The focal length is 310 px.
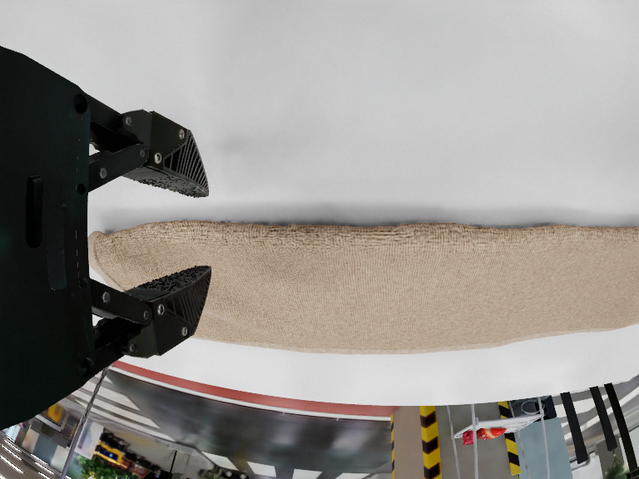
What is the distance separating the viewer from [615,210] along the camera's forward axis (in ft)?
0.630

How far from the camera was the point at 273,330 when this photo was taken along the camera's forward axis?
29.0cm

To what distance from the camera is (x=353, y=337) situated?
0.292m

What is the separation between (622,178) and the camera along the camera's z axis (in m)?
0.172

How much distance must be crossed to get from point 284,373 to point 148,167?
336 millimetres

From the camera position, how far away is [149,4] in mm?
133

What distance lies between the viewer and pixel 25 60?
0.039m

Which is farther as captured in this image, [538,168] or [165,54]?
[538,168]

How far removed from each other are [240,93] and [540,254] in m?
0.248

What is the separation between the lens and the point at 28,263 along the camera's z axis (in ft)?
0.156

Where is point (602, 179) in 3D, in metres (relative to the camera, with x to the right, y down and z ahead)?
(0.227, -0.048, 0.177)

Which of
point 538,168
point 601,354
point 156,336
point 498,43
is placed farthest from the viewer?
point 601,354

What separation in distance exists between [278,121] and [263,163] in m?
0.031

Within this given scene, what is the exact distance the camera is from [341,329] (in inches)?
11.22

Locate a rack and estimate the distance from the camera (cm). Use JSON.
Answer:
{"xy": [476, 424], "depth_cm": 142.3}

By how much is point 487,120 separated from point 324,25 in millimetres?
113

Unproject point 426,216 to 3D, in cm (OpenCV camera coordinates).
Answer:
(7.7, -1.6, 21.7)

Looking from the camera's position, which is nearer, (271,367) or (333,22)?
(333,22)
